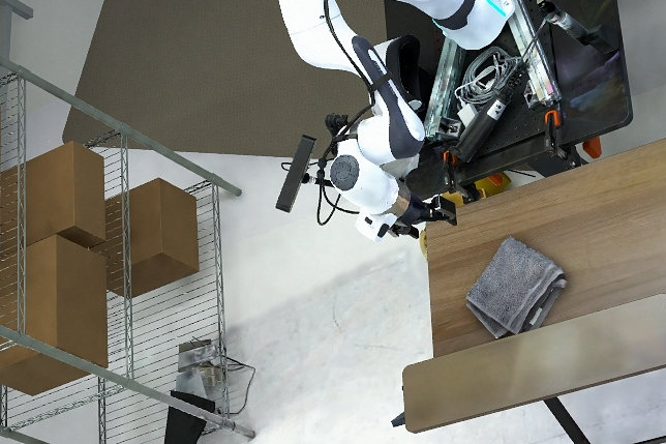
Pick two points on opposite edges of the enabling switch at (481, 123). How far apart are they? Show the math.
True size ≈ 25.4 cm
Edge pixels: (457, 157), (524, 63)
Apparent size = √((524 − 457)² + (157 − 63)²) = 115 px
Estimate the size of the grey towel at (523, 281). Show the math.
True size ≈ 20.0 cm
Edge pixels: (489, 331), (542, 254)
Apparent size = √((542 − 489)² + (331 − 254)²) = 93 px
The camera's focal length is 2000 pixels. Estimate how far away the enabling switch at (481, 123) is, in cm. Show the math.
Distance from the camera = focal length × true size / apparent size = 2000 × 25.4 / 115 = 441.7 cm
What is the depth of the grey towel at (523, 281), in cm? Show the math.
Distance from the camera = focal length × true size / apparent size = 2000 × 20.0 / 93 = 430.1 cm
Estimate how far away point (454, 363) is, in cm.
415.3
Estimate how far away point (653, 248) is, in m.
4.117
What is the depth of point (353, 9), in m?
5.859
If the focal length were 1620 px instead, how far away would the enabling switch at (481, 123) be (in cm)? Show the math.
Distance from the camera = focal length × true size / apparent size = 1620 × 25.4 / 115 = 357.8 cm
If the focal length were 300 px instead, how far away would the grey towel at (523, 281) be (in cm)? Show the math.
Distance from the camera = focal length × true size / apparent size = 300 × 20.0 / 93 = 64.5 cm
